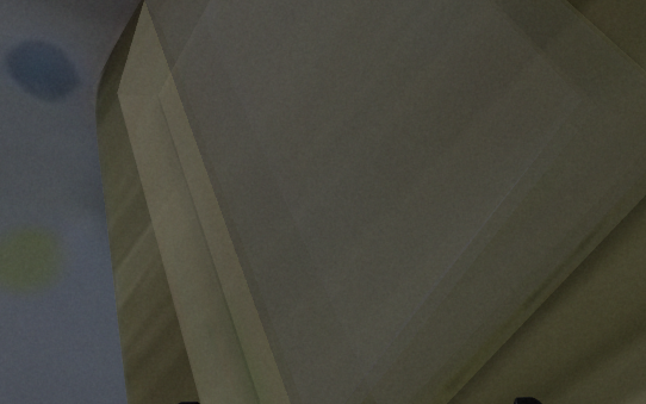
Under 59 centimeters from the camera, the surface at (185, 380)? Yes
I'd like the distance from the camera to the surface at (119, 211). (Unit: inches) Looks like 13.8 inches.
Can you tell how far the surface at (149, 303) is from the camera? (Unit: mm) 307 millimeters from the camera.
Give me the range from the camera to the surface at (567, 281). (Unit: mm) Maybe 149 millimeters.
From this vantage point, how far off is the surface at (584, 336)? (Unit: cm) Estimated at 14.3 centimeters.
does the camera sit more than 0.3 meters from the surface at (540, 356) No
